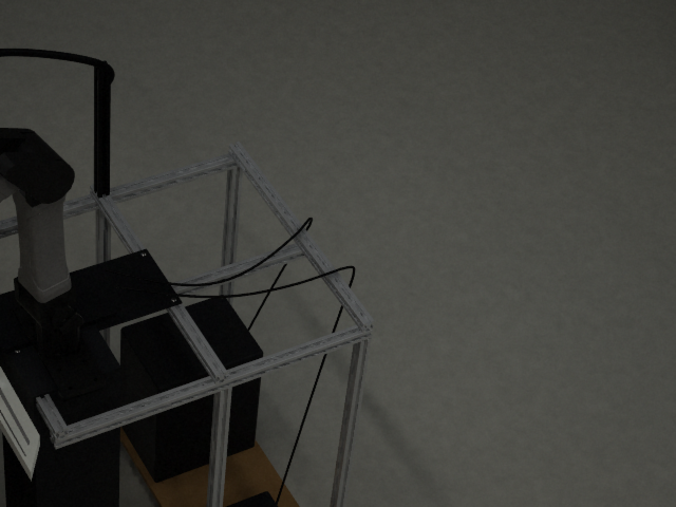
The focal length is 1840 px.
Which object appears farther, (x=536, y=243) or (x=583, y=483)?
(x=536, y=243)

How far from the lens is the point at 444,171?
4.152m

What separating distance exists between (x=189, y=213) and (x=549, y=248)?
78.5 cm

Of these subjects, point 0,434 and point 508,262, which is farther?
point 508,262

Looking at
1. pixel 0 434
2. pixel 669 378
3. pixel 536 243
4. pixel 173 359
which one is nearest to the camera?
pixel 173 359

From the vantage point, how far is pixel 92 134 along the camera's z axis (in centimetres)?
413.1

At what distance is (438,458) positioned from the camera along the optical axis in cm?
355.2

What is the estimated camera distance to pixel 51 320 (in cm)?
262.9

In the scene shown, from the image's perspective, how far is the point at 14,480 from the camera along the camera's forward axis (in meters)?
2.952

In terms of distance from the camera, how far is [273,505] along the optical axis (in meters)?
3.279

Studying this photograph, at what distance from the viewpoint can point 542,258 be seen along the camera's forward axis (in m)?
3.980

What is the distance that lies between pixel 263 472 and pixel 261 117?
1111 mm

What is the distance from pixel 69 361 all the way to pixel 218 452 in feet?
1.015

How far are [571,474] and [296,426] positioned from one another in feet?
1.774

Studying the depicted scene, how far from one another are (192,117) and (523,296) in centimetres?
88.4

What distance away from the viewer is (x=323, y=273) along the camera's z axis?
2934mm

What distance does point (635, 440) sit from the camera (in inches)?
142.98

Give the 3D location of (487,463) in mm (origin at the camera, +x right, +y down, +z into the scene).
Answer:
(288, 405, 3556)

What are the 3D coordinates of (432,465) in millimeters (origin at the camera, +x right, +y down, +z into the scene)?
(182, 407, 3540)

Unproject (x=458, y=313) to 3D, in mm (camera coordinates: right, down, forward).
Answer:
(252, 124, 3838)

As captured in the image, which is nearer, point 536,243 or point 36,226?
point 36,226

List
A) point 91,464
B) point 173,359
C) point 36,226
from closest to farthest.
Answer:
point 36,226, point 91,464, point 173,359

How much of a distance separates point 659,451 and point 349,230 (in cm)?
83.4
